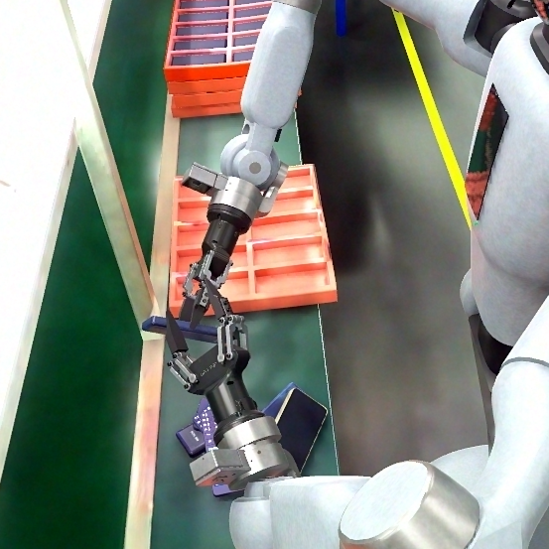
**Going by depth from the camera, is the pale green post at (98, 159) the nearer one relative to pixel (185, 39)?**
Yes

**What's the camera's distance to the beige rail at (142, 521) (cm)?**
118.1 cm

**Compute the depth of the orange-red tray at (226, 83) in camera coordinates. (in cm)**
191.5 cm

